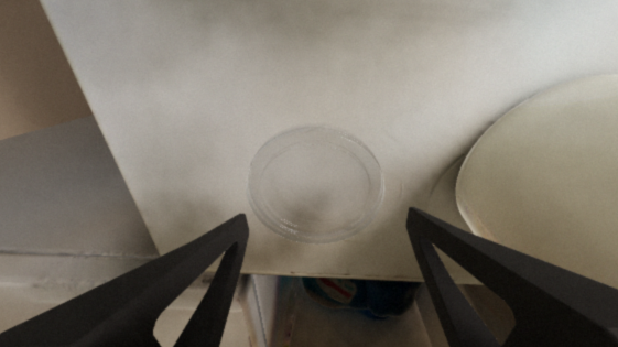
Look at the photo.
sideways + vertical offset from gripper axis to point <557, 114>
Roughly is fine. Reply in plain English. Answer: Approximately 6 in right and 2 in up.
What distance along the pointing axis separates the jaws from point <193, 49>? Roughly is fine. Reply in plain English. Answer: Roughly 3 in ahead of the tips.
Is the clear plastic lid at <307, 175> left or right of the robot hand? Reply in plain English. Answer: Left for the clear plastic lid at <307, 175>.
need to line the fingers up with point <193, 49>, which way, left or right? Reply in plain English. Answer: Left, no doubt.
Would moving the gripper 5.7 in in its pointing direction leave it still before the clear plastic lid at <307, 175>? Answer: No.
